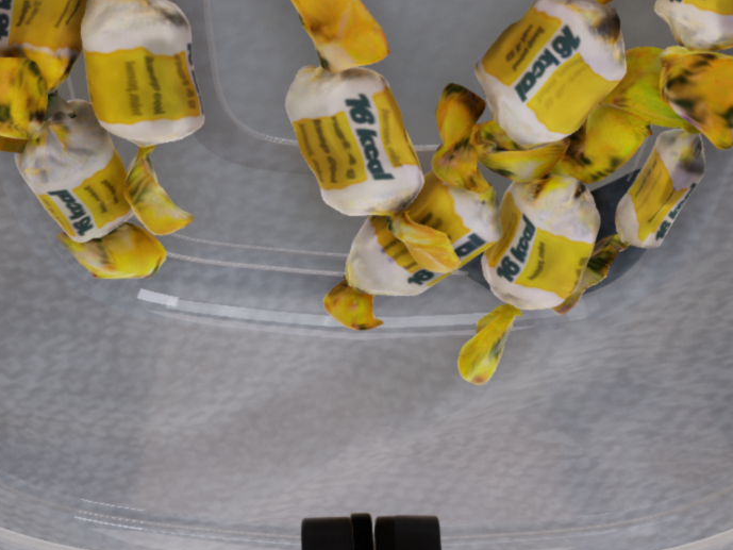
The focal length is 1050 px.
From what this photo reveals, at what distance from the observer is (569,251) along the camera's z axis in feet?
0.607

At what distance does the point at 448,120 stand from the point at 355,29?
0.026 meters

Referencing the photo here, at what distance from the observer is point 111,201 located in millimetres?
177

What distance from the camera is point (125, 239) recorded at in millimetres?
193

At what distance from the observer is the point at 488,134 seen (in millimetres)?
175

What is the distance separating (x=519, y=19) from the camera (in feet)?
0.563

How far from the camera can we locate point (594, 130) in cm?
18.1

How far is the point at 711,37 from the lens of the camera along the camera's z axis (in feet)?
0.524

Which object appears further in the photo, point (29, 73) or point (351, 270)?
point (351, 270)

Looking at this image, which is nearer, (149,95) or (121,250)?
(149,95)

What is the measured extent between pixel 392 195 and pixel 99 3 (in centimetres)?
5.5

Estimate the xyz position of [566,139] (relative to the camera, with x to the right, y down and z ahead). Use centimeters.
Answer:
(3.5, -2.3, 18.3)

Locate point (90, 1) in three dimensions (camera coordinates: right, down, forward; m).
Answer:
(-0.042, -0.042, 0.159)

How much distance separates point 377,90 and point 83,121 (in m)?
0.048

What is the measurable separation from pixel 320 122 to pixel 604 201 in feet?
0.195

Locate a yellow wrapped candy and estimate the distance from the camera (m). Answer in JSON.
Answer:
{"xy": [525, 86], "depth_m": 0.167}

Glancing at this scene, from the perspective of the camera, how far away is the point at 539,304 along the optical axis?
195 millimetres
